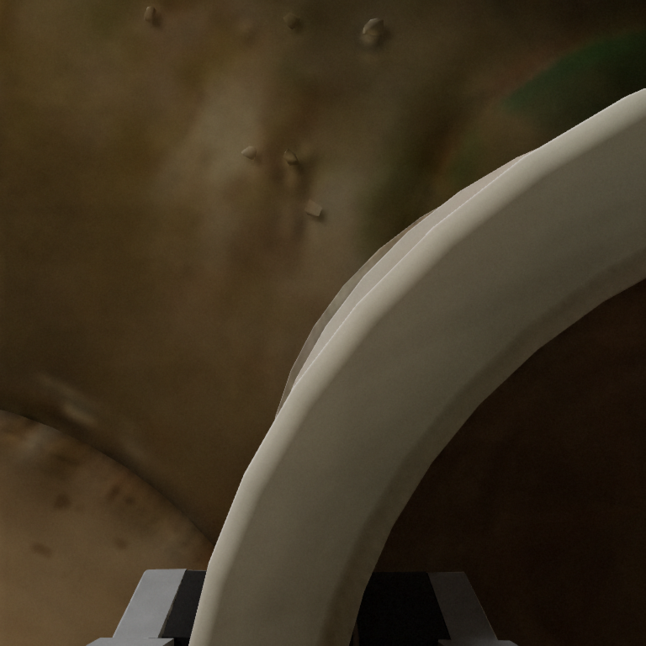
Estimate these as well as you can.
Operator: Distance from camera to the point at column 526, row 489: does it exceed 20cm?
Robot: no
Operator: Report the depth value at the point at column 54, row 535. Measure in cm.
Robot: approx. 18.9cm
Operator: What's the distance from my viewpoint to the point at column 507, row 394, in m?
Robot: approx. 0.117m
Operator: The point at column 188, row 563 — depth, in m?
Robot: approx. 0.194m
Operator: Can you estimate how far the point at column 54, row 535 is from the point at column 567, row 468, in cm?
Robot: approx. 14.0cm
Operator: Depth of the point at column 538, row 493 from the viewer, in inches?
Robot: approx. 4.8in
